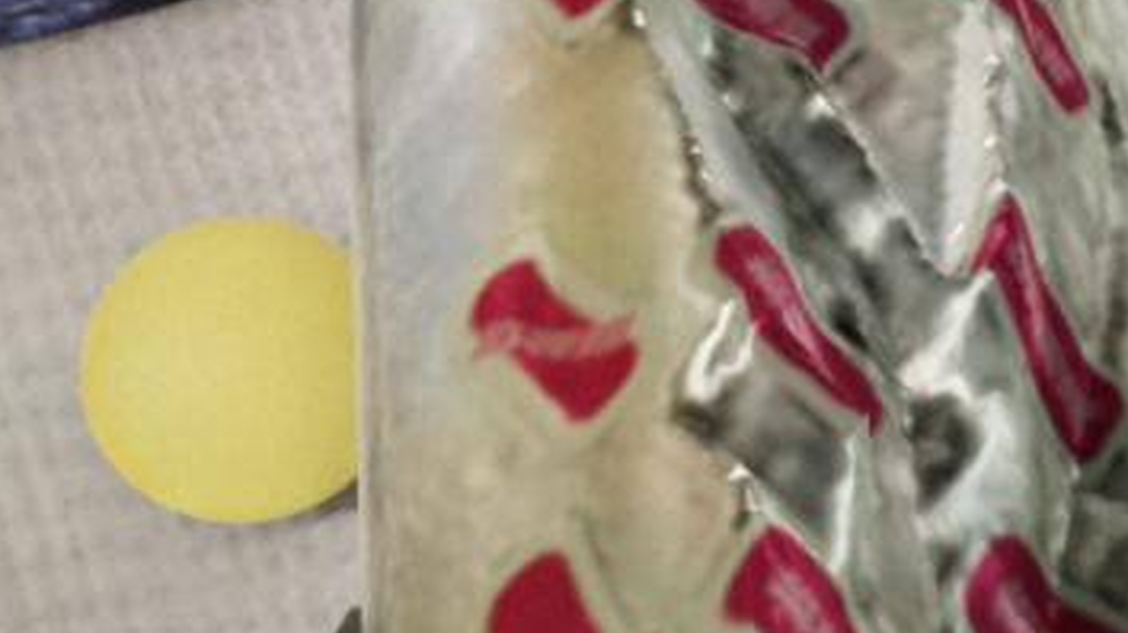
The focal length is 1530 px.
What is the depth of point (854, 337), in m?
0.14
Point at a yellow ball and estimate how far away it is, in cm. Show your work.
Pixel: (238, 375)
Endpoints: (218, 218), (218, 520)
Apparent size = 520 - 218 = 302 px
Physical size ≈ 5.9 cm
Depth = focal length × physical size / apparent size = 1530 × 5.9 / 302 = 29.9 cm
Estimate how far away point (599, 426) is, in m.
0.13
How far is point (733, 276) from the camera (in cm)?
13.2
